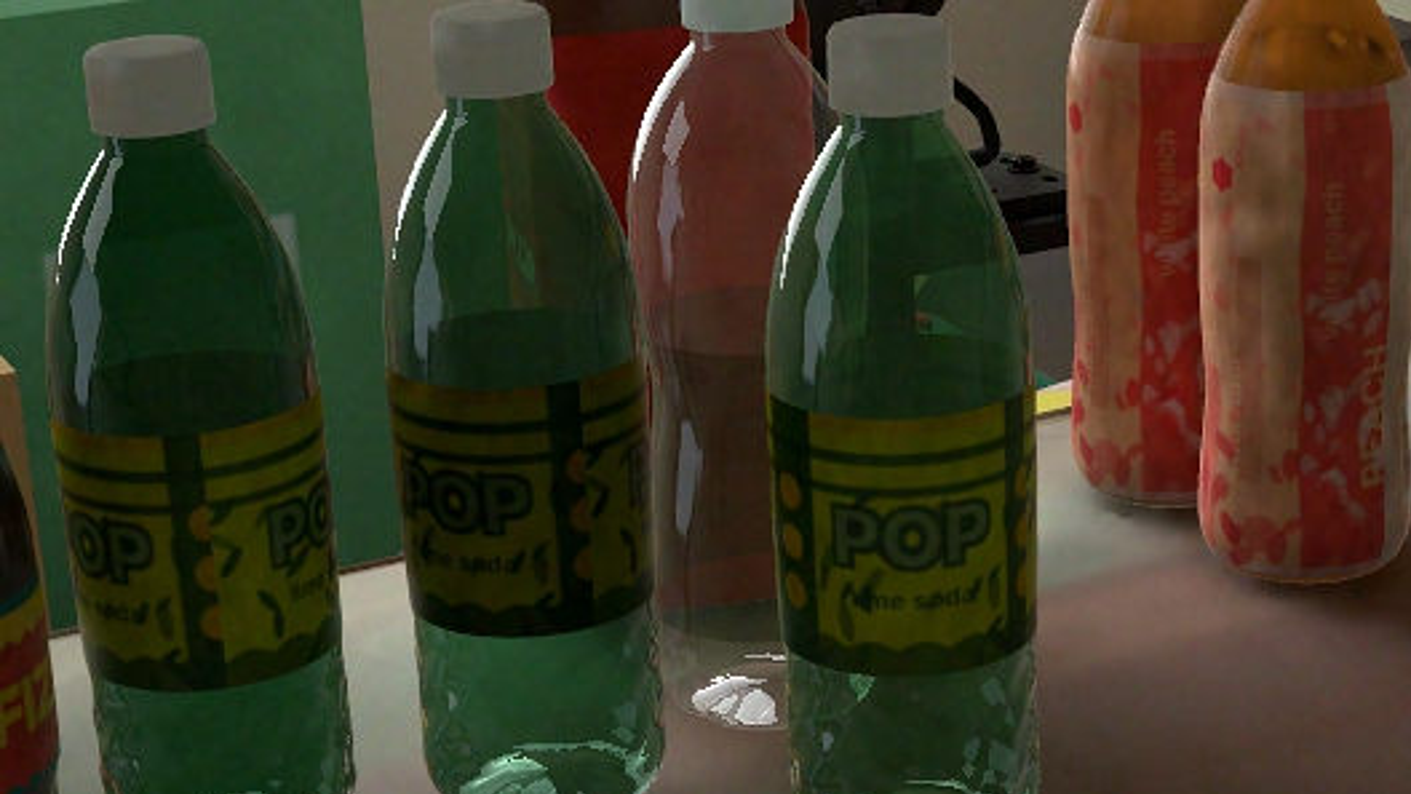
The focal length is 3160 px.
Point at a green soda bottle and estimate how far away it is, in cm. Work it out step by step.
Position in the image: (239, 616)
Edges: (64, 522), (331, 489)
Size in pixels = sqrt((331 - 64)**2 + (522 - 489)**2) = 269 px
Real size ~ 6.5 cm
Depth = focal length * real size / size in pixels = 3160 * 6.5 / 269 = 76.4 cm
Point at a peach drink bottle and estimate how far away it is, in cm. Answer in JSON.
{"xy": [1308, 429], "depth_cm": 93.9}
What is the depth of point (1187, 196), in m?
0.98
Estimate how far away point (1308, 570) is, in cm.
95.4
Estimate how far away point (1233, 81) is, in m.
0.92
